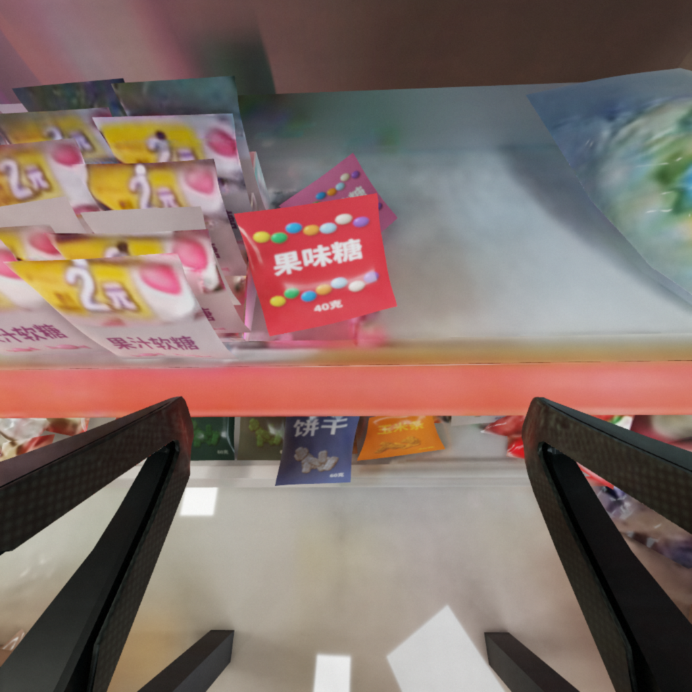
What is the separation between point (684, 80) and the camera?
0.843 feet

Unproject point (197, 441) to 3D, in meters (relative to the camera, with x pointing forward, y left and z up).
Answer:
(0.542, 0.252, -0.163)

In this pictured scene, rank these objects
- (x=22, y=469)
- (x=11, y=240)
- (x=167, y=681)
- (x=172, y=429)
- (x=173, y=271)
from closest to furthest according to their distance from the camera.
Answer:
1. (x=22, y=469)
2. (x=172, y=429)
3. (x=173, y=271)
4. (x=11, y=240)
5. (x=167, y=681)

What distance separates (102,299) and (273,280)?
9.1 centimetres

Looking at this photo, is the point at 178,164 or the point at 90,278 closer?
the point at 90,278

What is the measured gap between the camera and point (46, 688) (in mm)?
54

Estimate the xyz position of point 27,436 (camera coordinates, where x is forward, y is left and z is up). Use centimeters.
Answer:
(54.0, 54.0, -15.3)

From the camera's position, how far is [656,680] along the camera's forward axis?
0.179 ft

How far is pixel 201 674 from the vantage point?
0.445 metres

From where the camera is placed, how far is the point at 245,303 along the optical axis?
0.824 ft

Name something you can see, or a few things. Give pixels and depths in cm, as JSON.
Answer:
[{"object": "yellow label packet", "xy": [152, 309], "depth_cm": 17.6}]

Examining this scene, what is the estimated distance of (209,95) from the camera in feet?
0.730

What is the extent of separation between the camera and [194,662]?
0.446 meters

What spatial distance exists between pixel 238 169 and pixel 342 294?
0.393ft

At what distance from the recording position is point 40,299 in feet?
0.615

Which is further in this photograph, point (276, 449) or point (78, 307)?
point (276, 449)

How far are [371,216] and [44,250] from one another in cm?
19.7

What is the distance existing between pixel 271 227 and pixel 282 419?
0.398m
